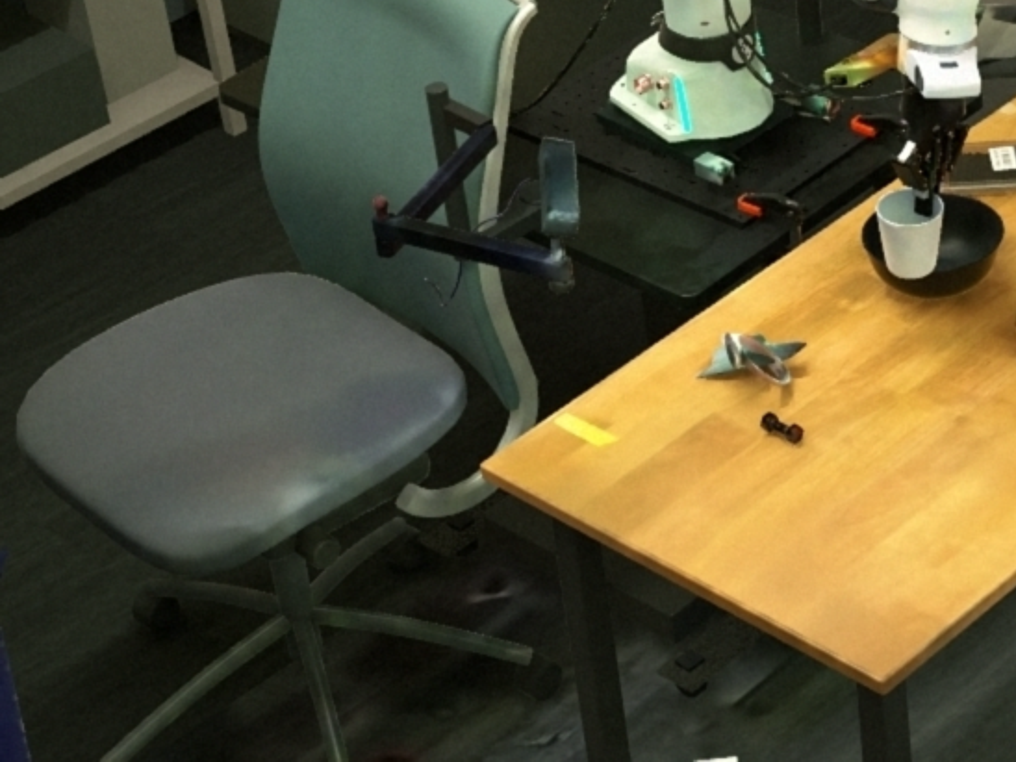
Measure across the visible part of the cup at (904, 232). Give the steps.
True span ≈ 6.7 cm
Endpoints: (881, 232), (939, 232)
Span in pixels = 939 − 881 = 58 px
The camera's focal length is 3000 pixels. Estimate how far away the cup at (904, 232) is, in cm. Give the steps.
Depth = focal length × true span / span in pixels = 3000 × 6.7 / 58 = 346.6 cm
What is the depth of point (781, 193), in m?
3.799
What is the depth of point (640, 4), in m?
4.271
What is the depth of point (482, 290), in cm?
380.0
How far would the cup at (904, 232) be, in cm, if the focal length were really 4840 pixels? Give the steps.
Depth = focal length × true span / span in pixels = 4840 × 6.7 / 58 = 559.1 cm
